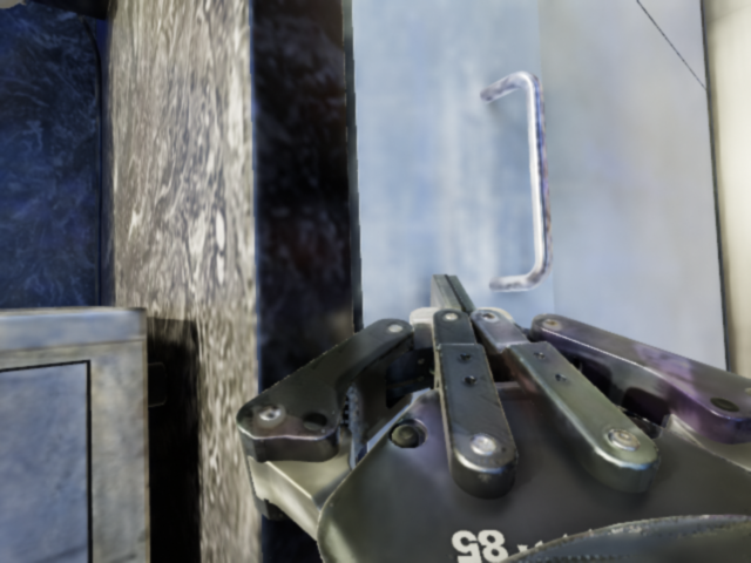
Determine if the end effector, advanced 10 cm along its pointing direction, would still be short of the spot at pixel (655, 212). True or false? true
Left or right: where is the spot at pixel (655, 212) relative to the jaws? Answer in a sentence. To center on the spot at pixel (655, 212), the arm must translate right.
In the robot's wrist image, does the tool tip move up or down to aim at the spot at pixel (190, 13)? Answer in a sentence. To point right at the spot at pixel (190, 13), the image-frame shift for the gripper is up.
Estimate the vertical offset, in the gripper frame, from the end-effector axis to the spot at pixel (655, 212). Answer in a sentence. The TCP, moving up or down in the end effector's frame to center on the spot at pixel (655, 212), needs to go 2.5 cm down.
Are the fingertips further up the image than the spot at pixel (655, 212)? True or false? False.
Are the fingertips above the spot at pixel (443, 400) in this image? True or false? True.
